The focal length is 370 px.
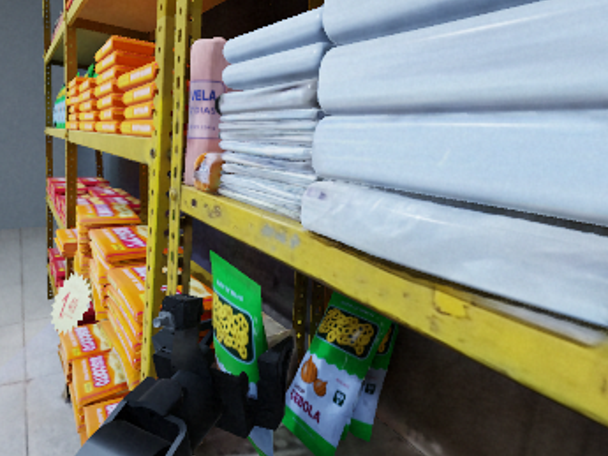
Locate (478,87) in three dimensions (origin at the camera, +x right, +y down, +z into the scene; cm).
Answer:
(7.0, -5.9, 15.2)

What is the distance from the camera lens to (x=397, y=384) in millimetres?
573

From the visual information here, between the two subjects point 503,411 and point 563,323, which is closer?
point 563,323

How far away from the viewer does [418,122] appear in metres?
0.177

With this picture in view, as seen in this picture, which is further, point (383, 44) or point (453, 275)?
point (383, 44)

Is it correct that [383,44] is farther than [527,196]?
Yes

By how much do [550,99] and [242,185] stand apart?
23.2 cm

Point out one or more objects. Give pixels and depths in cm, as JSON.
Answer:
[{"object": "yellow steel rack", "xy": [177, 222], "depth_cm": 41.3}]

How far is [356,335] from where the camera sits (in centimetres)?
53.8

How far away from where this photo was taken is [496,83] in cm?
14.7

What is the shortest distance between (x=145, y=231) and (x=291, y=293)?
14.37 inches

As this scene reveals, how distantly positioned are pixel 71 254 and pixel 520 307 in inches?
44.90

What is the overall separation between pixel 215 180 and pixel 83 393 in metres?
0.874

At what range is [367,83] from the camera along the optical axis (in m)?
0.194

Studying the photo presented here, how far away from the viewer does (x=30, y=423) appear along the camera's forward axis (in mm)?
1176

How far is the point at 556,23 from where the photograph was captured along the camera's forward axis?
131 millimetres

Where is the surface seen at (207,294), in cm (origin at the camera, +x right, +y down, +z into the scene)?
(-16.0, 10.3, 58.6)

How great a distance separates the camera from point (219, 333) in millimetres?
396
